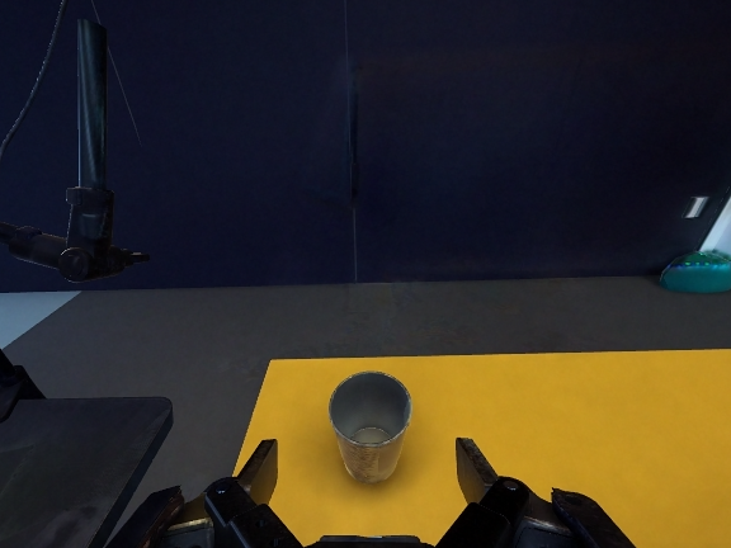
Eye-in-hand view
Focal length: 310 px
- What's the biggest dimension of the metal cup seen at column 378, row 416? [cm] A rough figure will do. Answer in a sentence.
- Judging from the image, the metal cup seen at column 378, row 416 is about 8cm long.
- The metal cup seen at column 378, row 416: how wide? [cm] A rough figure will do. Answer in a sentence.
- Side to side, the width of the metal cup seen at column 378, row 416 is about 6cm.
